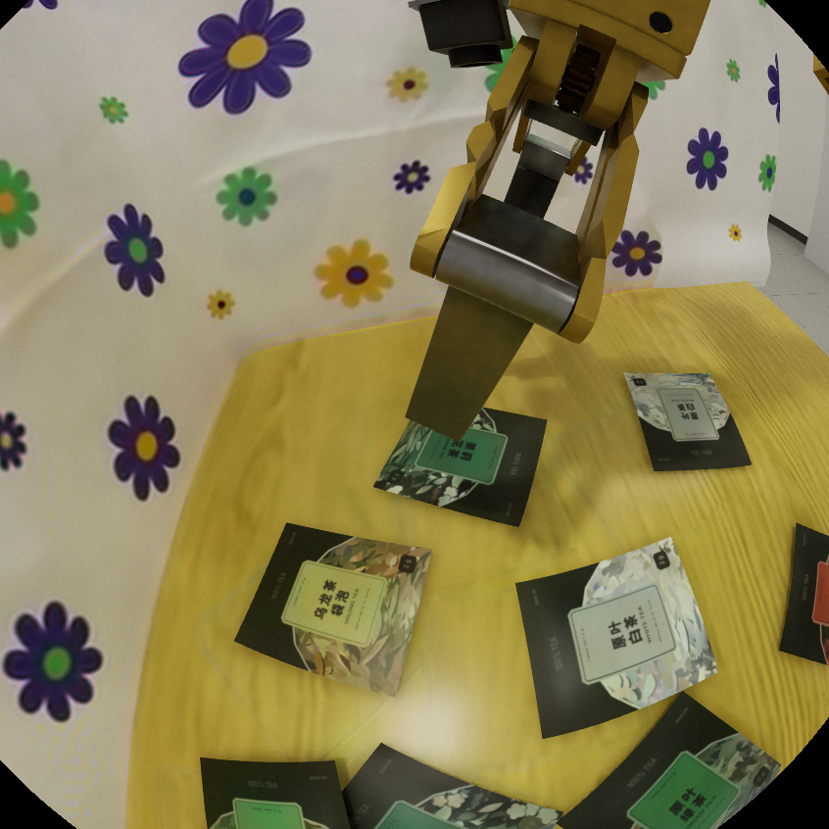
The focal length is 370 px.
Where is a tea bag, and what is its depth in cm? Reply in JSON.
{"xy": [450, 476], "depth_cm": 20.7}
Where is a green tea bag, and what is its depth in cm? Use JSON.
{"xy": [677, 707], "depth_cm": 8.5}
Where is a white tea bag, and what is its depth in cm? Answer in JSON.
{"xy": [641, 625], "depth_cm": 12.0}
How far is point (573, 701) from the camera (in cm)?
10.7
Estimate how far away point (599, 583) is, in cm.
14.3
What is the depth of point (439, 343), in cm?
9.8
